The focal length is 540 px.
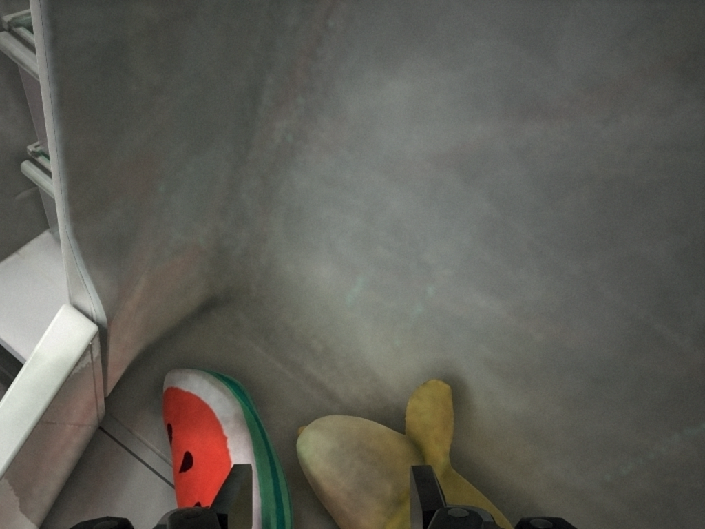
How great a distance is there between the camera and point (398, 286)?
234 mm

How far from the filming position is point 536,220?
0.592 feet

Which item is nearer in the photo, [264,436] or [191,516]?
[191,516]

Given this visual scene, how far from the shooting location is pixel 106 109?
14.0 cm

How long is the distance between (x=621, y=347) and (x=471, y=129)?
0.09m

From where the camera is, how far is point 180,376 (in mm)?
251

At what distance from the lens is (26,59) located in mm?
672

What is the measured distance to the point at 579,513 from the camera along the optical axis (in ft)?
0.86

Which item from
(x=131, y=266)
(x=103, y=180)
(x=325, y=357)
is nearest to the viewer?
(x=103, y=180)

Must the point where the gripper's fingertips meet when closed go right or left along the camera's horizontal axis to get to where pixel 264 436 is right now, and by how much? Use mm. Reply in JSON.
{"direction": "left", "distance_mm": 32}

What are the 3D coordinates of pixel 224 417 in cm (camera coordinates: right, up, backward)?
(-5.5, -6.5, -23.1)

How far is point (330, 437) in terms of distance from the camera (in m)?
0.23

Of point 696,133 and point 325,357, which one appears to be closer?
point 696,133

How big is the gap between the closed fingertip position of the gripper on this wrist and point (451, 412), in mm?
76

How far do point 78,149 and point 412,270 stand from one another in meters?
0.13

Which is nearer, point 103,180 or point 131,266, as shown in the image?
point 103,180

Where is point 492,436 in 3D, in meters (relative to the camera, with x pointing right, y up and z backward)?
(0.067, -0.083, -0.261)

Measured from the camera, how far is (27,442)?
0.17 metres

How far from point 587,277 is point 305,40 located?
123 millimetres

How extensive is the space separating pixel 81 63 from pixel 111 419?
188mm

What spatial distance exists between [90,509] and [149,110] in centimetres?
18.1

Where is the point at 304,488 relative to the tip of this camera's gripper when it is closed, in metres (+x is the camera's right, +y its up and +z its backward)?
(-0.017, -0.034, -0.088)

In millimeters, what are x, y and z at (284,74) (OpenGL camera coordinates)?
(-24, 67, -191)

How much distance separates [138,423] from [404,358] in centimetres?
13.1

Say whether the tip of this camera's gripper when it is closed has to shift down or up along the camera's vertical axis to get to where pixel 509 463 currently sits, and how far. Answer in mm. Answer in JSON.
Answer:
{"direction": "down", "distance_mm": 22}

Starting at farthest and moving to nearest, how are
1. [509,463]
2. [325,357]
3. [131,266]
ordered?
[325,357]
[509,463]
[131,266]

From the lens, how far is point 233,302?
303 millimetres
